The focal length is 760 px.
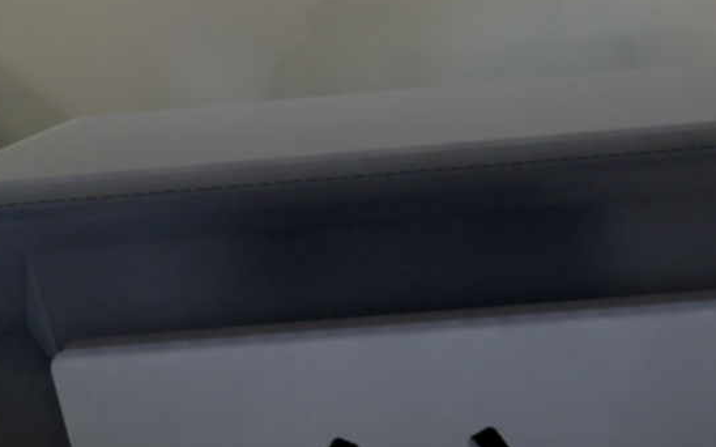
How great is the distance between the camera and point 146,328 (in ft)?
0.196

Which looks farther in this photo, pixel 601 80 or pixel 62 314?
pixel 601 80

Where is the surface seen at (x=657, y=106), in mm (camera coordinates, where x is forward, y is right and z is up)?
(66, 26, 10)

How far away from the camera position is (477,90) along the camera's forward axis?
0.084 m

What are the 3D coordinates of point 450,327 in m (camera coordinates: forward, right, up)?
(0.056, 0.007, -0.008)

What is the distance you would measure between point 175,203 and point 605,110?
38 millimetres

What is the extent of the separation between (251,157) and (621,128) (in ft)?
0.096

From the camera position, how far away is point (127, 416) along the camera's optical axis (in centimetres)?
5.9

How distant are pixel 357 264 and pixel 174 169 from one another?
0.016 meters

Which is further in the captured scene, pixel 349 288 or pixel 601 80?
pixel 601 80

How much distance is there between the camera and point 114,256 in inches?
2.37

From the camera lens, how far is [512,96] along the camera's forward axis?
79 mm

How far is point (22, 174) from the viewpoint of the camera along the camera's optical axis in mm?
64

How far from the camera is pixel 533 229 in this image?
58 millimetres

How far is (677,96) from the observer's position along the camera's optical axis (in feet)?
0.231

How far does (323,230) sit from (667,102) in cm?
3.4

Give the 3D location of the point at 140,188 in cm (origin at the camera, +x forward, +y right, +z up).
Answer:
(6.1, -1.7, 0.3)

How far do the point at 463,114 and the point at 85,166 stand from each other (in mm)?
34

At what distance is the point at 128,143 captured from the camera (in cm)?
7.3
